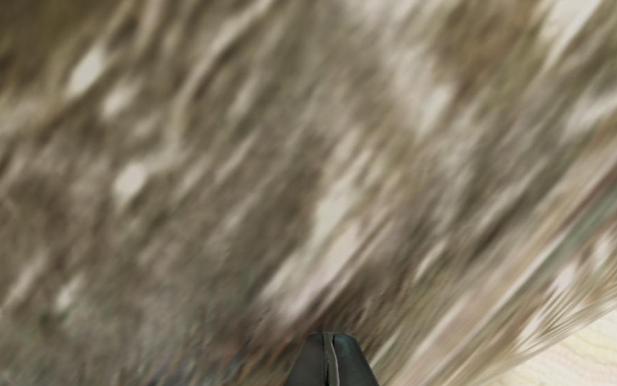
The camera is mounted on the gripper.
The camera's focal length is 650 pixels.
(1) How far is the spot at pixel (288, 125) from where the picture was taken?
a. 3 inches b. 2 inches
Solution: a.
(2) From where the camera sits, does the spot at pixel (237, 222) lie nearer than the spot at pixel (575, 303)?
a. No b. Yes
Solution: b.
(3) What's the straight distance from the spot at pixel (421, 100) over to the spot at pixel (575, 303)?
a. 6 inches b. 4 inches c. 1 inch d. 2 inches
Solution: d.
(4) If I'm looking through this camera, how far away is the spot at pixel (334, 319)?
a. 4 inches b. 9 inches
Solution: a.
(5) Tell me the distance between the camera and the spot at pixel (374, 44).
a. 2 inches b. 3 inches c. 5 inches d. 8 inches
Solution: b.
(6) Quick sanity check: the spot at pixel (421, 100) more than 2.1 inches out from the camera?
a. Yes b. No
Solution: a.
